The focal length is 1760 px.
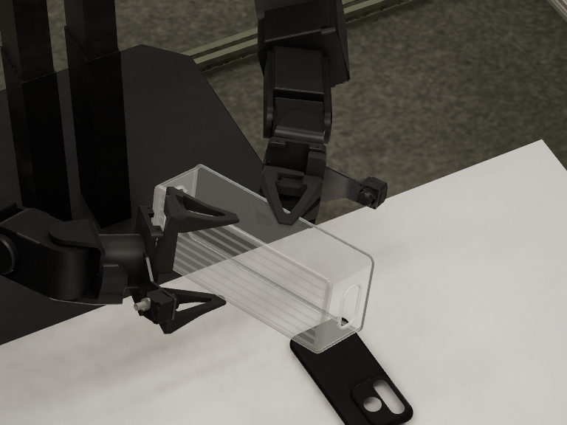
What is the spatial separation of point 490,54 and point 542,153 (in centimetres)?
103.5

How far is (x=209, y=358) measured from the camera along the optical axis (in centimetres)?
204.9

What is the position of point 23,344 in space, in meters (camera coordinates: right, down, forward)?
(-0.304, 0.155, 2.058)

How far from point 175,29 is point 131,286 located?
1.534 meters

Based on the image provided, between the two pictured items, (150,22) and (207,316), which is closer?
(207,316)

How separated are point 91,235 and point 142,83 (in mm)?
1071

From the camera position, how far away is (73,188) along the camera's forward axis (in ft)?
8.870

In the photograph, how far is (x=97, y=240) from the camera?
180.5cm

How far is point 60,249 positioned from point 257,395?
34.5 centimetres

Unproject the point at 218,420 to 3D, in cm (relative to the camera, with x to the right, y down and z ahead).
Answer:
(-7.4, 23.7, 199.2)

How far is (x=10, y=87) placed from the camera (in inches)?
95.79

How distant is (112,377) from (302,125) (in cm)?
36.5

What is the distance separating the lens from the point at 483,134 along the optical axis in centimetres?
315.0

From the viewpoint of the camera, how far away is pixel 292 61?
7.010ft

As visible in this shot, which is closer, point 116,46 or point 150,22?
point 116,46

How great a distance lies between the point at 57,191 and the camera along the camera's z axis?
2.545 meters

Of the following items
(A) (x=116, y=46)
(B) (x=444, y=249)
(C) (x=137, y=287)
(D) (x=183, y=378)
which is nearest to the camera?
(C) (x=137, y=287)

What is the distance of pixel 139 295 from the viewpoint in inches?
73.04

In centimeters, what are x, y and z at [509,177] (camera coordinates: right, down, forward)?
(29.0, -4.5, 224.6)

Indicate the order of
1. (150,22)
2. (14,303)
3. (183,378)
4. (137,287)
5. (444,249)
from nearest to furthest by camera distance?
(137,287)
(183,378)
(444,249)
(14,303)
(150,22)

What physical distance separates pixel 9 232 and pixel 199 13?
158.8cm

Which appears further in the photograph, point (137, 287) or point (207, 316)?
point (207, 316)

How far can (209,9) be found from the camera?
11.002 ft
